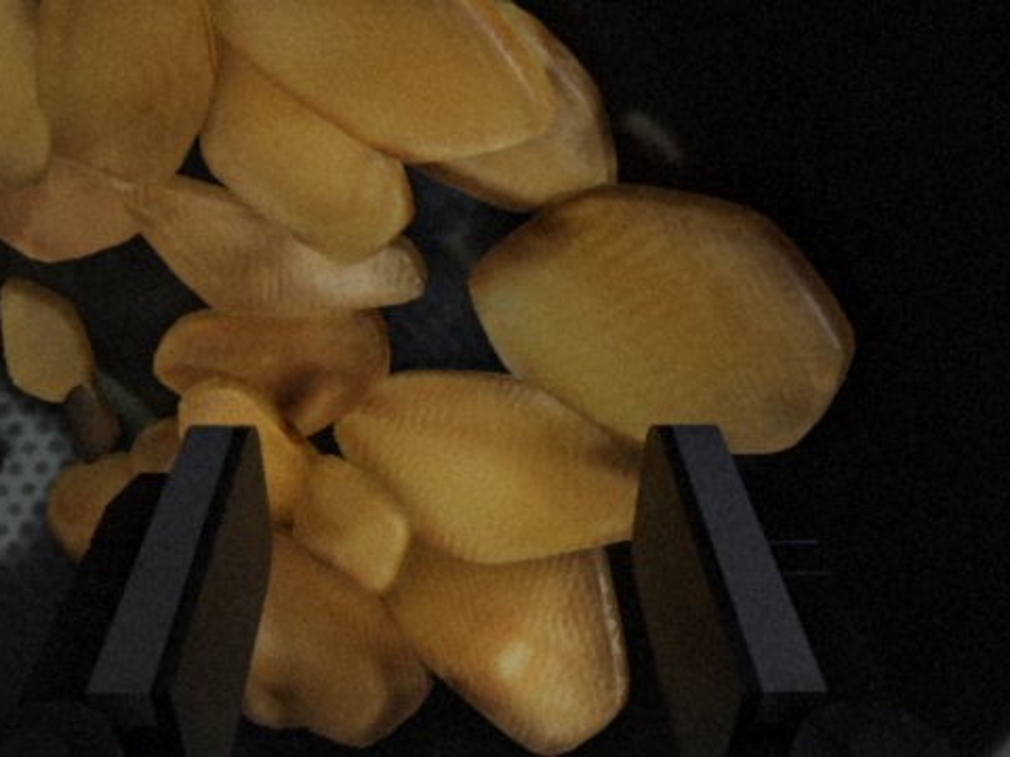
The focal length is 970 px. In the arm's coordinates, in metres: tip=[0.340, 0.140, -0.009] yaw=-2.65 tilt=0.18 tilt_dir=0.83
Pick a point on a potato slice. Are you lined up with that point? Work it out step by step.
Potato slice: pixel (41, 348)
Where the gripper would land: (530, 180)
Gap right in the image ≈ -0.119 m
Gap up in the image ≈ -0.063 m
Image right, in the arm's axes = (cos(yaw), sin(yaw)) = (cos(-2.65), sin(-2.65)) = (-0.882, -0.472)
Image up, in the arm's axes = (-sin(yaw), cos(yaw)) = (0.472, -0.882)
Move = gap right · image right + gap up · image up = -0.119 · (-0.882, -0.472) + (-0.063) · (0.472, -0.882) = (0.075, 0.112) m
Target = tip + move = (0.340, 0.140) + (0.075, 0.112) = (0.415, 0.252) m
Distance to move = √(0.075² + 0.112²) = 0.135 m
Lined up (within 0.02 m)? 0.135 ≥ 0.02, so no
